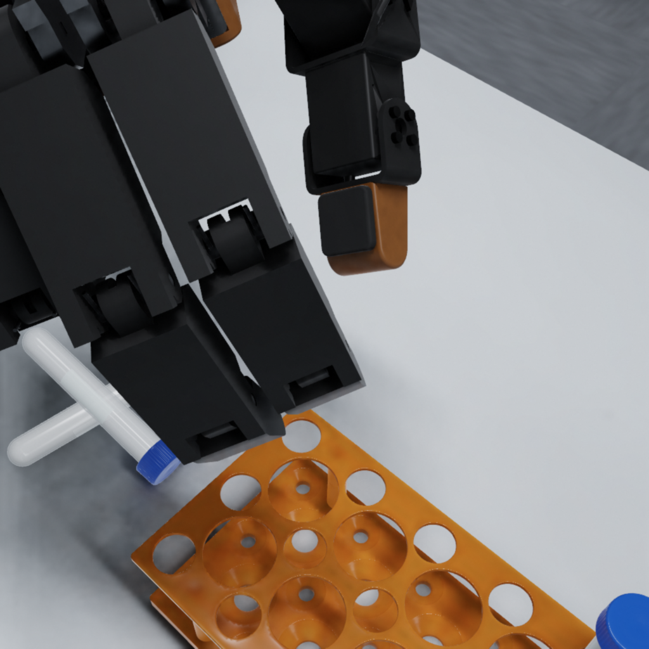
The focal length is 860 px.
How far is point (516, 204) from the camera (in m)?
0.542
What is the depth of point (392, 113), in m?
0.279
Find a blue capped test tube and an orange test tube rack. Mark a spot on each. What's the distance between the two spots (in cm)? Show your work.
Blue capped test tube: at (46, 349), depth ≈ 42.2 cm
Orange test tube rack: at (328, 505), depth ≈ 40.5 cm
Offset in the image plane ≈ 15.6 cm
Depth offset = 42.2 − 40.5 = 1.7 cm
Straight-line distance = √(offset in the image plane² + depth offset²) = √(15.6² + 1.7²) = 15.7 cm
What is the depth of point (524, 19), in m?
1.983
